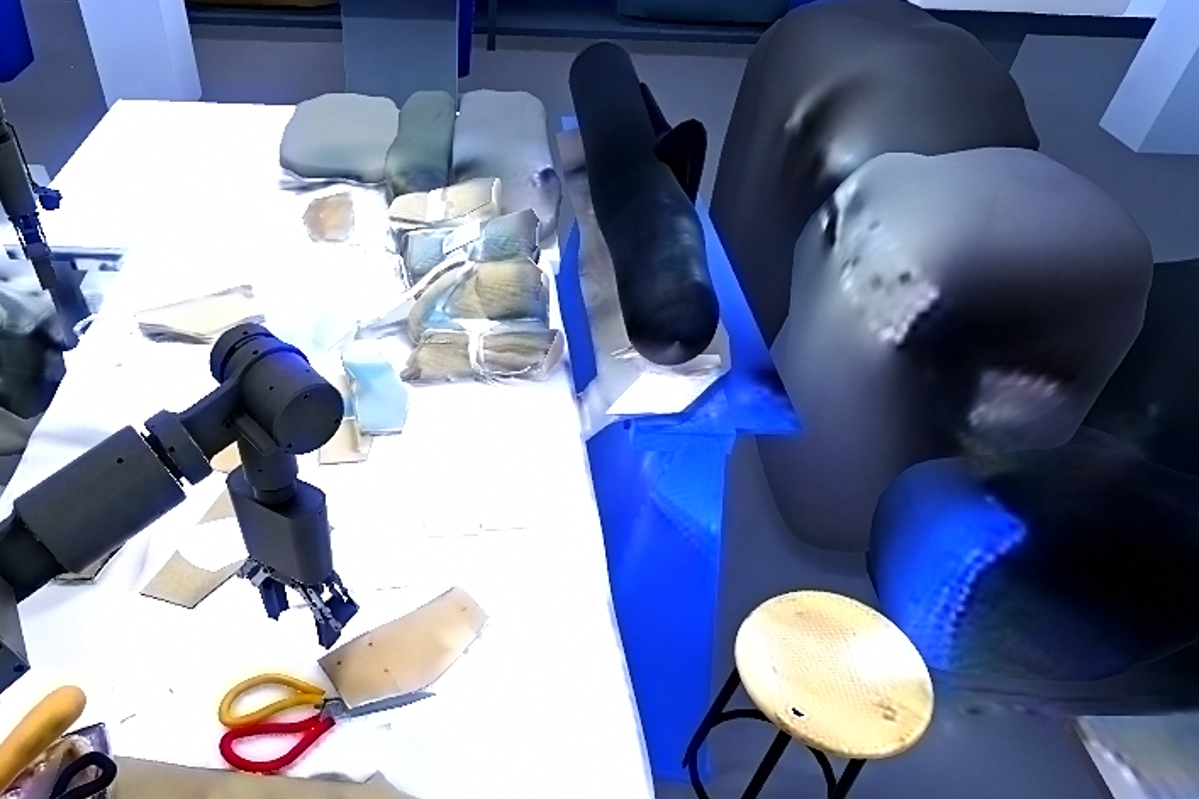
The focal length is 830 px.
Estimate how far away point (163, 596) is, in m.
0.95
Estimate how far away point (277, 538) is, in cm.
75.4
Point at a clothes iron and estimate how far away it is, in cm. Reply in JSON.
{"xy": [41, 782], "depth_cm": 73.7}
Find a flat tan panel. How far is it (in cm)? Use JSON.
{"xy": [409, 664], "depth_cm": 89.9}
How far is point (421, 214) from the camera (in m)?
1.40
